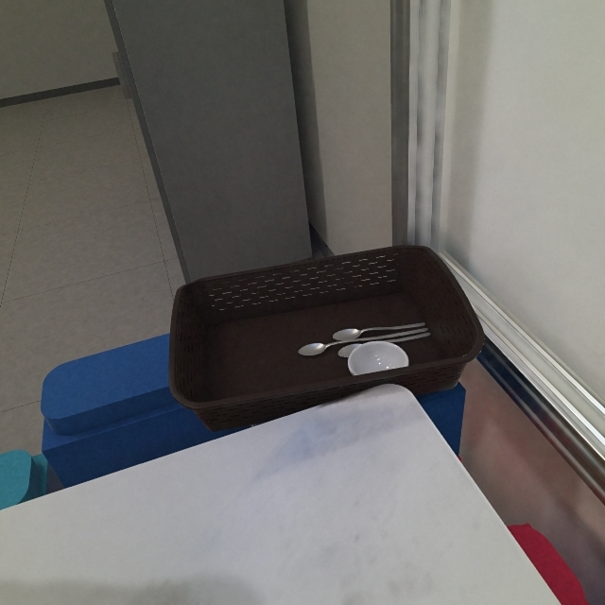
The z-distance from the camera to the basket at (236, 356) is 82.8 cm.
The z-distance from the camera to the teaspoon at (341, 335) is 83.9 cm.
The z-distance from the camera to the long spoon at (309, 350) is 81.9 cm.
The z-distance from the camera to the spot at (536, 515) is 92.3 cm.
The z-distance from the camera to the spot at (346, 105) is 137.1 cm.
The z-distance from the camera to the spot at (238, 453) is 62.0 cm.
